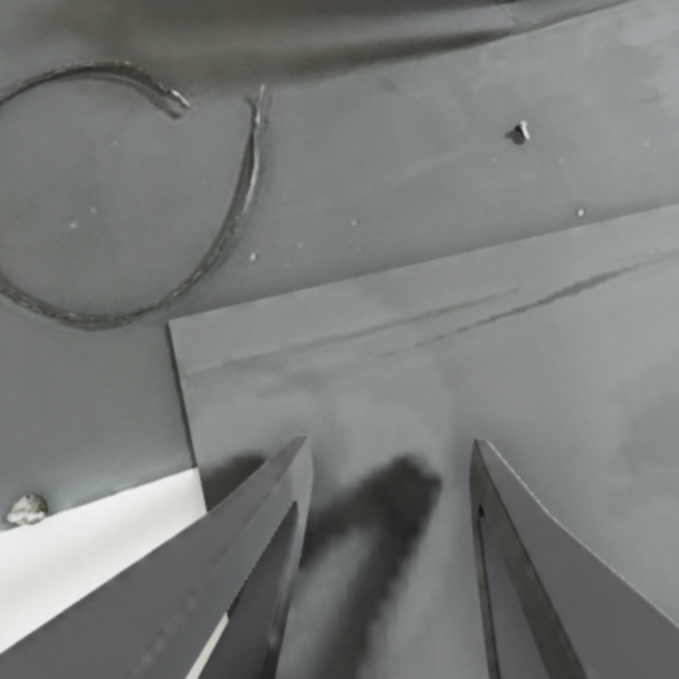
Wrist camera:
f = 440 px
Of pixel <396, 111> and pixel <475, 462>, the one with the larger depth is pixel <396, 111>.
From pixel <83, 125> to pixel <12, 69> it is 2.8 cm.
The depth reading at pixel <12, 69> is 15.0 cm.
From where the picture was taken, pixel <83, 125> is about 14.5 cm away.
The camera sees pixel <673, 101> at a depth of 10.9 cm.
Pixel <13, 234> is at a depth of 14.8 cm.
